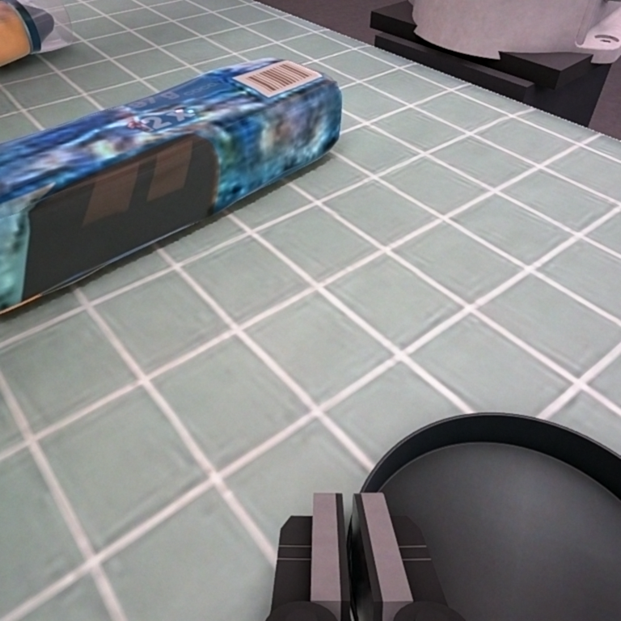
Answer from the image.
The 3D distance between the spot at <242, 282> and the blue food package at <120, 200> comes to 5.7 centimetres.
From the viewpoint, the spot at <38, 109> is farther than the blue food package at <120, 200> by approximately 12.8 centimetres.
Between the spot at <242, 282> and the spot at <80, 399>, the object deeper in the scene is the spot at <242, 282>.
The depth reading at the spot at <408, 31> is 43.6 centimetres.
